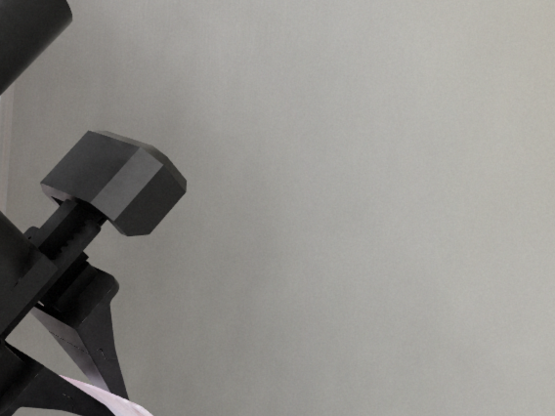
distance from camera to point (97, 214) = 523mm
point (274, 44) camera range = 762mm
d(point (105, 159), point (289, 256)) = 247mm
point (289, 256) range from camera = 759mm
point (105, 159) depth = 532mm
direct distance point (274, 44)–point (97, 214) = 272mm
